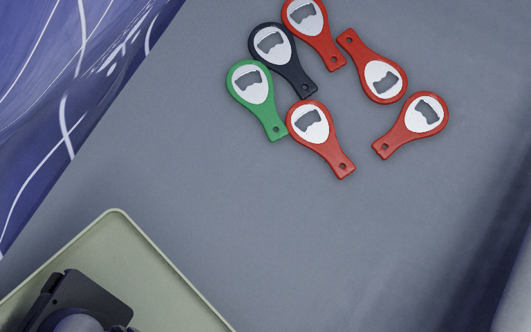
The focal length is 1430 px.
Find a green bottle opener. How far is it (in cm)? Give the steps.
Location: (254, 100)
Edge pixels: (238, 61), (278, 140)
Span in pixels = √((278 - 238)² + (140 - 61)²) = 89 px
Physical span ≈ 9.5 cm
Depth = focal length · physical span / span in pixels = 1430 · 9.5 / 89 = 152.6 cm
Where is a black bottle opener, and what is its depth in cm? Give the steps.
Location: (281, 61)
Edge pixels: (253, 28), (308, 76)
Span in pixels = √((308 - 253)² + (76 - 28)²) = 73 px
Physical span ≈ 7.7 cm
Depth = focal length · physical span / span in pixels = 1430 · 7.7 / 73 = 150.8 cm
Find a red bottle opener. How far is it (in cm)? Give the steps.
Location: (415, 124)
Edge pixels: (380, 158), (441, 98)
Span in pixels = √((441 - 380)² + (158 - 98)²) = 86 px
Physical span ≈ 9.5 cm
Depth = focal length · physical span / span in pixels = 1430 · 9.5 / 86 = 158.0 cm
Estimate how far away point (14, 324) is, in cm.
121.1
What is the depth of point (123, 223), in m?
1.25
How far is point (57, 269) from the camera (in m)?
1.23
